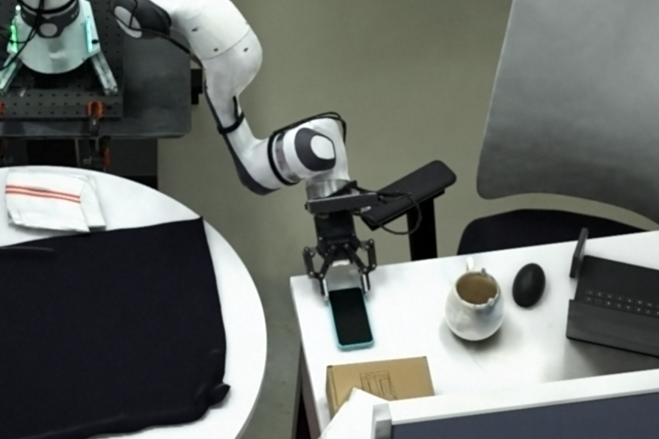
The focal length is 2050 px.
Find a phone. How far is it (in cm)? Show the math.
Location: (345, 316)
Edges: (332, 321), (367, 314)
Apparent size = √((367 - 332)² + (321 - 314)²) = 36 px
Real size ≈ 7.0 cm
Depth = focal length · real size / apparent size = 2050 · 7.0 / 36 = 398.6 cm
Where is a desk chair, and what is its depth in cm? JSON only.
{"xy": [578, 40], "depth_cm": 405.5}
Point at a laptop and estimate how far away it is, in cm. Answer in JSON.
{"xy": [626, 293], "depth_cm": 389.2}
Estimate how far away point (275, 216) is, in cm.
503.9
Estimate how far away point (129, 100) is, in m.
4.190
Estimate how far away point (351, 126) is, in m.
5.246
